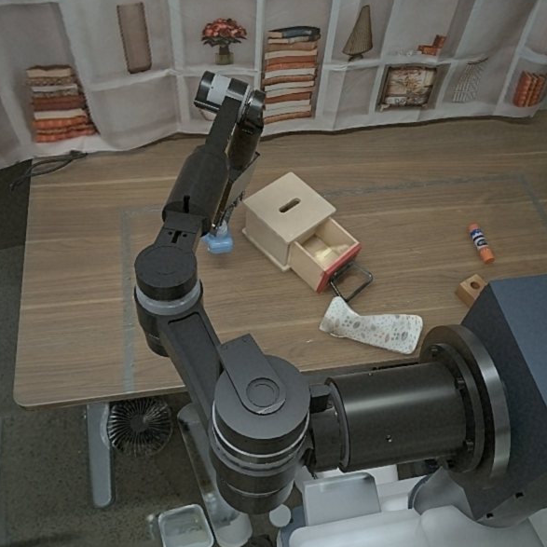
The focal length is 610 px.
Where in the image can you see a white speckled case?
(403,337)

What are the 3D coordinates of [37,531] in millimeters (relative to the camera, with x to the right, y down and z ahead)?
(-701, 768, 1831)

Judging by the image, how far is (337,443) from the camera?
565mm

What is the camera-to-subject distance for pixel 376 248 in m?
1.44

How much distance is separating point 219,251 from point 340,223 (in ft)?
1.13

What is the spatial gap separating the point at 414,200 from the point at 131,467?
1.21 metres

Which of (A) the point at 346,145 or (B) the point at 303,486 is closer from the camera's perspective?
(B) the point at 303,486

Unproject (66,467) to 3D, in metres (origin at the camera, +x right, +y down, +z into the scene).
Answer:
(-0.654, 0.613, 1.945)

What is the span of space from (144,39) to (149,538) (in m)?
1.40

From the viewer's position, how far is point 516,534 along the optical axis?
0.92 metres

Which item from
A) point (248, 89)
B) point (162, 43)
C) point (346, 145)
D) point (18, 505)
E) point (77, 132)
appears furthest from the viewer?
point (18, 505)

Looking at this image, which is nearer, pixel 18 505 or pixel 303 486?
pixel 303 486

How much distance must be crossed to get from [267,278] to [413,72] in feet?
2.20

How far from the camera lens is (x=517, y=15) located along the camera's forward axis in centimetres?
147.3

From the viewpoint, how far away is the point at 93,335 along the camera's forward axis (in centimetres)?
125.0

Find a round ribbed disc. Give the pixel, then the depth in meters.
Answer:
(138, 430), 1.945 meters

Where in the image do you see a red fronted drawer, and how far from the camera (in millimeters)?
(334, 252), 1414 millimeters

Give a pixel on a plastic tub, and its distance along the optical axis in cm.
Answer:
(184, 526), 186.8 cm

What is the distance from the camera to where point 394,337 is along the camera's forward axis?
1.27 meters

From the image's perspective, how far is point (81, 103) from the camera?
142.9 cm

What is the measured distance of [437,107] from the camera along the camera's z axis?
1.67 meters

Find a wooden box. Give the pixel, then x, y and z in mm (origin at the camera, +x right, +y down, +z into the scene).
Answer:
(296, 213), at (51, -130, 1335)
